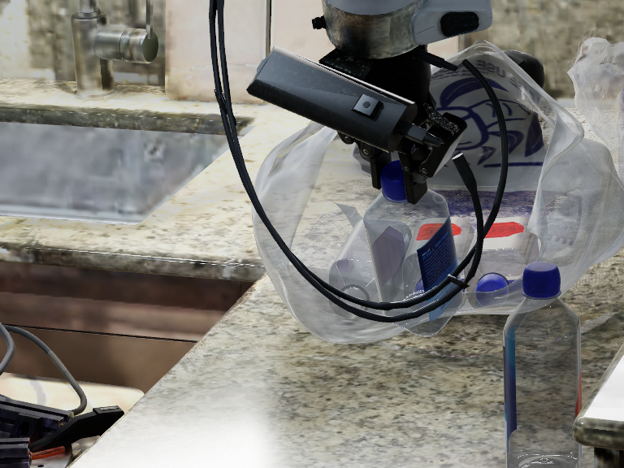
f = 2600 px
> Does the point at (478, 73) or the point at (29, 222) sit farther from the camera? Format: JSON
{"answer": "point at (29, 222)"}
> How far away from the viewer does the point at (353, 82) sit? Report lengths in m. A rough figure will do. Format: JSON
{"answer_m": 2.0}
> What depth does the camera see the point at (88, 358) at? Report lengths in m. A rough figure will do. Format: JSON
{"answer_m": 2.9}
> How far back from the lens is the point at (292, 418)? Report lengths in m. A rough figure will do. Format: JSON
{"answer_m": 2.3}
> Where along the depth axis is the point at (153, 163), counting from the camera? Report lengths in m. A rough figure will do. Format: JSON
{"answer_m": 3.3}
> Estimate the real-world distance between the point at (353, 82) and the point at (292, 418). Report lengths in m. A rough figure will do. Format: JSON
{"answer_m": 0.4}
